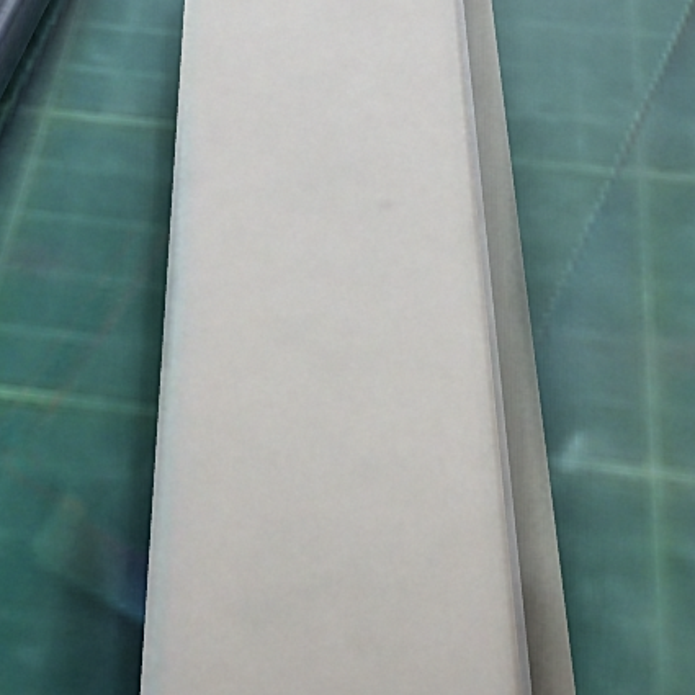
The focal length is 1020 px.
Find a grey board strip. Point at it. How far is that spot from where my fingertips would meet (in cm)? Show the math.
Where the fingertips would meet: pixel (295, 363), depth ≈ 8.2 cm
Grey board strip: pixel (300, 318), depth ≈ 13.0 cm
Forward = object depth - fingertip depth = 13.0 - 8.2 = 4.8 cm
Right of the fingertips ≈ 0.1 cm
Down from the fingertips ≈ 0.1 cm
Distance = sqrt(forward^2 + right^2 + down^2) = sqrt(4.8^2 + 0.1^2 + 0.1^2) = 4.8 cm
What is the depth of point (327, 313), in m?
0.130
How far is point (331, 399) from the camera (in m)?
0.125
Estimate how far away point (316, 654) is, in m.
0.110
